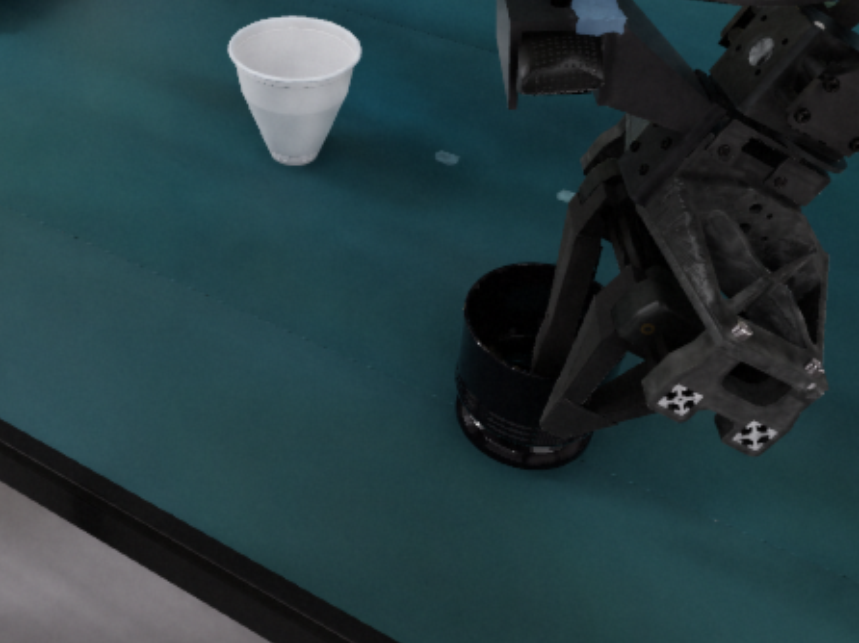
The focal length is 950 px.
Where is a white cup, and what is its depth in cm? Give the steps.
Position in the image: (297, 97)
Edge pixels: (283, 17), (325, 137)
Span in the image = √((325 − 283)² + (137 − 17)²) = 127 px
Actual span ≈ 8.2 cm
Depth = focal length × actual span ÷ span in the image = 950 × 8.2 ÷ 127 = 61.3 cm
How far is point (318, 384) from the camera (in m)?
0.47
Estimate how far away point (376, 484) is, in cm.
42.8
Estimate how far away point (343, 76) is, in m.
0.57
